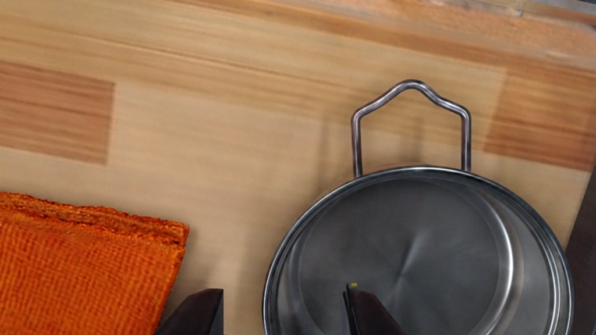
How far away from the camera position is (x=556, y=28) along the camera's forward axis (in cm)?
17.5

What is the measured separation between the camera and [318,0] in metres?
0.17

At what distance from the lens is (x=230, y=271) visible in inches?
7.73

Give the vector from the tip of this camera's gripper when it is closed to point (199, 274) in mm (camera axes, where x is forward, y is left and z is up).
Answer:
(24, 33, 9)

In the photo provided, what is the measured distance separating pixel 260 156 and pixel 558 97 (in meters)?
0.11

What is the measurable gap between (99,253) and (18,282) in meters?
0.04

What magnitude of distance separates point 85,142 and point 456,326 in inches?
6.20

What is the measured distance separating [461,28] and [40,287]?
0.583ft

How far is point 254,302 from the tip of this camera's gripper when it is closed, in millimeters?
30

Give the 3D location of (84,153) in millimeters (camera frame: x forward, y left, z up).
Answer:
(185, 77, 5)

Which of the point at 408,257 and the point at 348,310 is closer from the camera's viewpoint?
the point at 348,310

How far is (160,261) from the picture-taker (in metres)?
0.18

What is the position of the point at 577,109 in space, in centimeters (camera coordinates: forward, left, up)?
(18.2, -10.0, 2.1)

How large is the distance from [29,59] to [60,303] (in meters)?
0.09

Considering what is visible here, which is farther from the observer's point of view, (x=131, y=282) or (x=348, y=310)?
(x=131, y=282)

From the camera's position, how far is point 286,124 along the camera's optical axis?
18.3 cm

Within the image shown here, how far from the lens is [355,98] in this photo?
180 millimetres

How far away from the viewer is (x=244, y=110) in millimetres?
181

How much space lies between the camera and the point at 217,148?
18.5 cm

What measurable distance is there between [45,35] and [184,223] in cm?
8.1

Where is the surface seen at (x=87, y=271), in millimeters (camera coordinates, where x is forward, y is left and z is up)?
(186, 77, -38)

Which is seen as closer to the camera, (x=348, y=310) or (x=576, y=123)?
(x=348, y=310)

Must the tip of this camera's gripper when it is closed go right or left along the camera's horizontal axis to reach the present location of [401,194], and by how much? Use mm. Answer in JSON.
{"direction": "right", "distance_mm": 43}

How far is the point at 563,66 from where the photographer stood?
0.584ft
